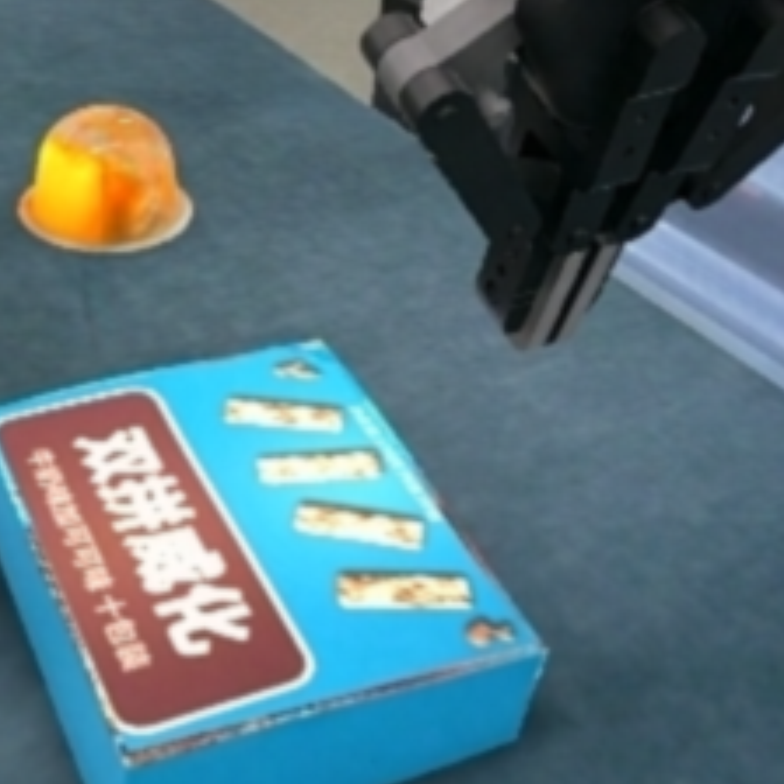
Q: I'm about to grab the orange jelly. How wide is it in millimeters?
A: 70 mm
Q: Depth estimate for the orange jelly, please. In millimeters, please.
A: 662 mm
